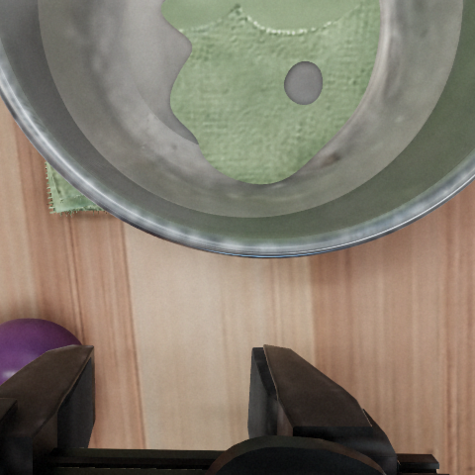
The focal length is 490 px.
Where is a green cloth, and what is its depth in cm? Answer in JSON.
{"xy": [234, 132], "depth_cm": 14.6}
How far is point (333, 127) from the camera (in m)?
0.147
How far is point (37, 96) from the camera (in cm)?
10.8
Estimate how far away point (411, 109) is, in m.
0.135
